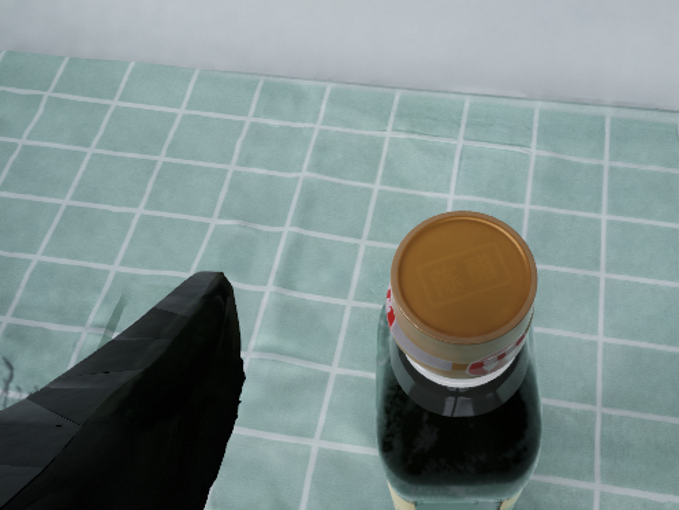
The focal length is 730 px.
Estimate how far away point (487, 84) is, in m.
0.498
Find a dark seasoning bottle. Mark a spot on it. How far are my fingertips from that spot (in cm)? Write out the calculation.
Where the fingertips would meet: pixel (473, 322), depth ≈ 11.9 cm
Dark seasoning bottle: pixel (472, 338), depth ≈ 15.1 cm
Ahead = object depth - fingertip depth = 15.1 - 11.9 = 3.2 cm
Right of the fingertips ≈ 0.1 cm
Down from the fingertips ≈ 1.0 cm
Total distance = √(ahead² + right² + down²) = √(3.2² + 0.1² + 1.0²) = 3.4 cm
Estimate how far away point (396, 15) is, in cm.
45.4
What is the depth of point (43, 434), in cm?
7.3
